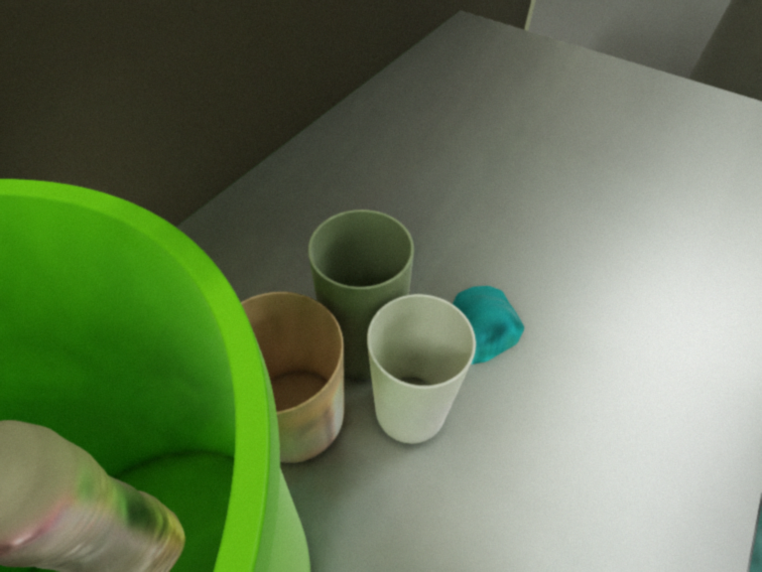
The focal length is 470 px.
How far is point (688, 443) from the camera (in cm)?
48.2
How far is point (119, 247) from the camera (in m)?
0.229
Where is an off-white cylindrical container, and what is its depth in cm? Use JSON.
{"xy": [416, 407], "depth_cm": 38.8}
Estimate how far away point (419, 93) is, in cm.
85.9
